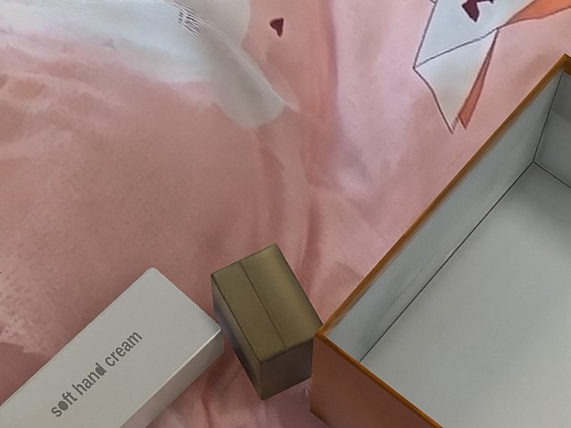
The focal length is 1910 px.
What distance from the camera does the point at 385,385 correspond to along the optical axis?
90.9 cm

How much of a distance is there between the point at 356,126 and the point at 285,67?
2.06 inches

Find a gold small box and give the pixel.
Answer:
[270, 308]

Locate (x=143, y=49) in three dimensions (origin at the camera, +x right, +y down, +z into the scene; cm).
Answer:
(-7.8, -9.0, 104.8)

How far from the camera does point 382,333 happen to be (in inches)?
41.08

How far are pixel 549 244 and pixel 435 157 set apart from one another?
8.3cm

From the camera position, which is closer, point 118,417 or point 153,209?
point 118,417

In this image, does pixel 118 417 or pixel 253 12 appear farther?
pixel 253 12

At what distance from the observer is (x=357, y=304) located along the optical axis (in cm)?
94.4

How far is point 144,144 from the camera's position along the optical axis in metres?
1.057

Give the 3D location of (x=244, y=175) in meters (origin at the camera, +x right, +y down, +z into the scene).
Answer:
(-0.023, -0.022, 1.077)

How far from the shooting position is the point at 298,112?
1.069 meters

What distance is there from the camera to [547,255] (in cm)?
106.5

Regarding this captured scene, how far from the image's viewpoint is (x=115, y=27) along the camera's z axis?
1.040 m

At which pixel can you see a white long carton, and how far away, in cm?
(144,325), 101.6 cm

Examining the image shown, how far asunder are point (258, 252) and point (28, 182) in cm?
13.1

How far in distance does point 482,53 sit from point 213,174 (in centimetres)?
17.1

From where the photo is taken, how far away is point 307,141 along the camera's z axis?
1073 millimetres
